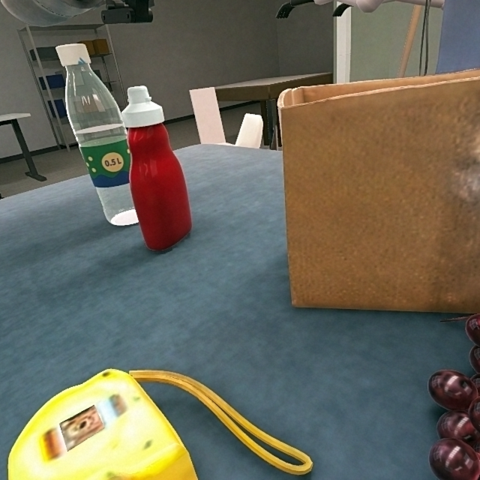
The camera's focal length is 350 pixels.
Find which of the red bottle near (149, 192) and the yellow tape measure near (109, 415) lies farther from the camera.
red bottle
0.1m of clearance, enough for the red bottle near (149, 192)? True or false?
True
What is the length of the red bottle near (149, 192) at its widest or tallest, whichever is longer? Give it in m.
0.135
